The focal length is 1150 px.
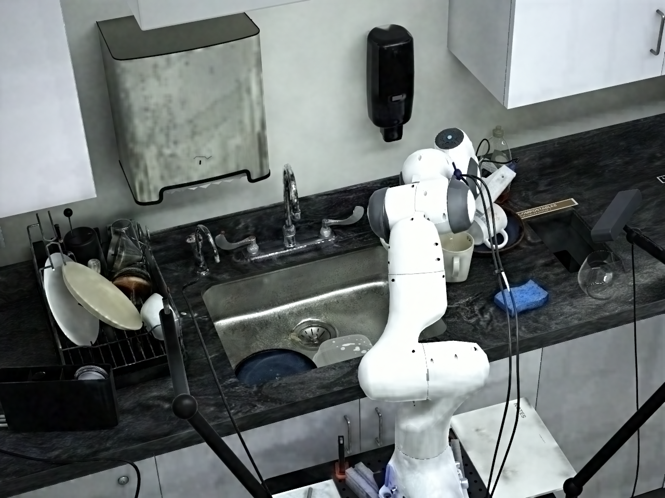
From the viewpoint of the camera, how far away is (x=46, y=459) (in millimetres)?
2447

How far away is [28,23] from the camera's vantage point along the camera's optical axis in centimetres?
216.1

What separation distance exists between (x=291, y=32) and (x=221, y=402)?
89.1 cm

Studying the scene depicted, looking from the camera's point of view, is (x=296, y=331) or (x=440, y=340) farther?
(x=296, y=331)

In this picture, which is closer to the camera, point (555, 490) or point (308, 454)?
point (555, 490)

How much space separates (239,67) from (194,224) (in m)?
0.576

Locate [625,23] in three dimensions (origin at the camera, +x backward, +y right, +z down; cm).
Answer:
(-265.1, 67.6, -52.2)

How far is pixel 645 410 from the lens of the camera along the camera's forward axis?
85.41 inches

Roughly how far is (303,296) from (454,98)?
65.9 cm

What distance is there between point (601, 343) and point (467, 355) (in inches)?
29.50

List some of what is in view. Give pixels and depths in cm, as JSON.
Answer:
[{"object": "beige plate", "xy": [110, 303], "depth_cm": 261.7}, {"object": "faucet handle", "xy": [354, 218], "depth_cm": 300.1}, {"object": "utensil holder", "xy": [26, 399], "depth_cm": 245.3}]

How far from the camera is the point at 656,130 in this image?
3.330 m

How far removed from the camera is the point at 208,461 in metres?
2.599

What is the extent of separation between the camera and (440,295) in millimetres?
2210

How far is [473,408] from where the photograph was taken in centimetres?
281.6

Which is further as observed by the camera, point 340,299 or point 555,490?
point 340,299

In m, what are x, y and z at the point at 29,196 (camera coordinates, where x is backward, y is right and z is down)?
(-2.374, -0.625, -0.109)

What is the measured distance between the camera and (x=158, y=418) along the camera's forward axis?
254.8cm
